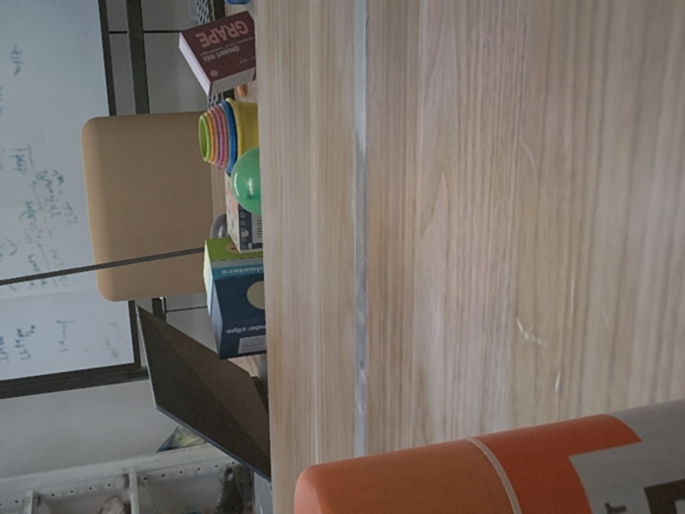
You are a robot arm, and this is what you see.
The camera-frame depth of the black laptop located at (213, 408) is 941 millimetres.
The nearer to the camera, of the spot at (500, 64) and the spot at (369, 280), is the spot at (500, 64).
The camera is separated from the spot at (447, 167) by 309 millimetres.
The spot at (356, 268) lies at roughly 437 millimetres from the camera.
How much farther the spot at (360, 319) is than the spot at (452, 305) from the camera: 121 millimetres.
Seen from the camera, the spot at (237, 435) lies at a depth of 921 millimetres.
